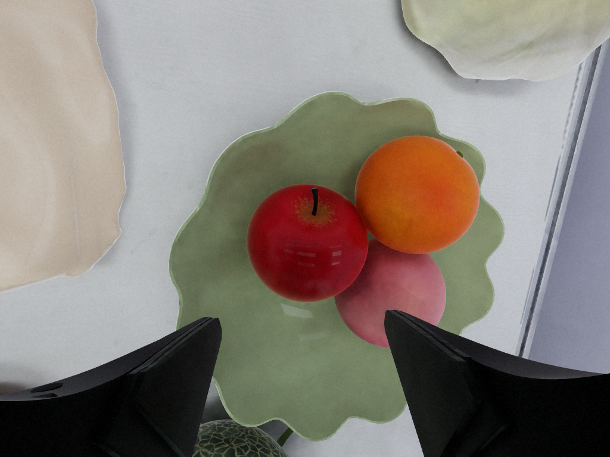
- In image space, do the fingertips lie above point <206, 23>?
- no
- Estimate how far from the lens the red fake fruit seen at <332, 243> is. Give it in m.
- 0.164 m
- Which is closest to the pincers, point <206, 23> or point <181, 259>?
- point <181, 259>
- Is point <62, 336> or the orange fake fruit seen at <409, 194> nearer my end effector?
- the orange fake fruit seen at <409, 194>
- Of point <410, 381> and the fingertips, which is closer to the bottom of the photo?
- point <410, 381>
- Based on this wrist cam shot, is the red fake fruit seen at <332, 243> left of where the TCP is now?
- no
